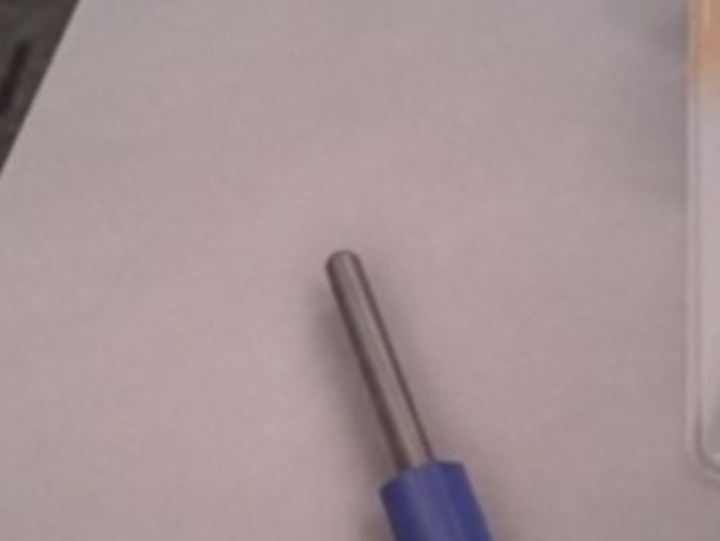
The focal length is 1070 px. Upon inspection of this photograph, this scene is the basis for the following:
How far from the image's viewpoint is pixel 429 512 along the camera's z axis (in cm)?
16.0

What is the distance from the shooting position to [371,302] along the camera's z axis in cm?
18.7

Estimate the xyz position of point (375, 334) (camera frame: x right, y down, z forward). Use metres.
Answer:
(0.003, 0.011, 0.182)

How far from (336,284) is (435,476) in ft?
0.14

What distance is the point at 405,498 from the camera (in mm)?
163

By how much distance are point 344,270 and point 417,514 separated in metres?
0.05

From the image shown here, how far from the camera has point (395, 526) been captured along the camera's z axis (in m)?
0.16

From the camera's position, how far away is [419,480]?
6.43 inches

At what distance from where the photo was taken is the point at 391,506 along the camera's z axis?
0.540ft

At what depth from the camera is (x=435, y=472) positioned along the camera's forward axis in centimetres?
16.4

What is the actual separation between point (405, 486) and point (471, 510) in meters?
0.01

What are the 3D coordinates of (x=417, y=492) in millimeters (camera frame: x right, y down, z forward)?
(9, 34, 162)

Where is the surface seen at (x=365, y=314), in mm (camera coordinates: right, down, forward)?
(1, 8, 185)

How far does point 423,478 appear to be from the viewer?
0.16 meters

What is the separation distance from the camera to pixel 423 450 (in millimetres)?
171
